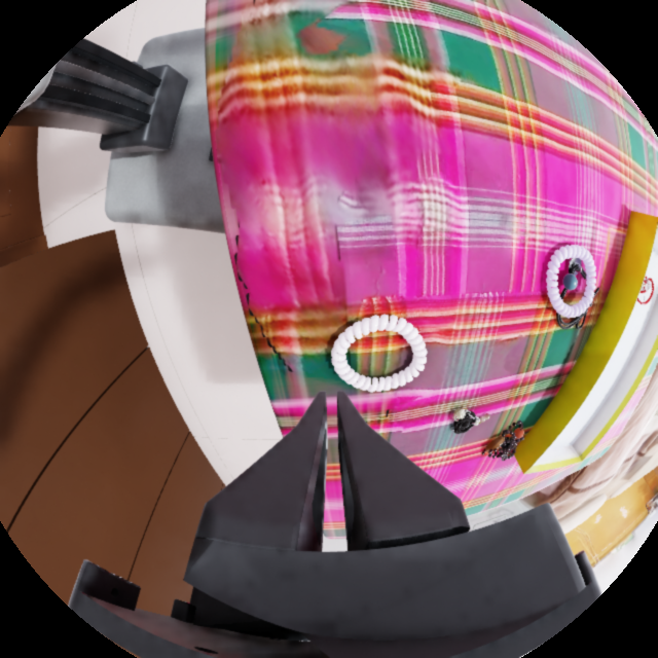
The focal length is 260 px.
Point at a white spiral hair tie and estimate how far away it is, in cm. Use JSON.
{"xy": [412, 335], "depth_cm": 14.7}
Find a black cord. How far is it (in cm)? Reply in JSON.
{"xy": [572, 280], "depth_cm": 12.6}
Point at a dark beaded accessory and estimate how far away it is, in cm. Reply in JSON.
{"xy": [508, 446], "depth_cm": 19.7}
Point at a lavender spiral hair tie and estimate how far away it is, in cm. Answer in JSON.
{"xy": [573, 252], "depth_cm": 11.8}
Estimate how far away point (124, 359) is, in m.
0.595
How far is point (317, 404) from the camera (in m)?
0.093
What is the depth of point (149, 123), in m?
0.261
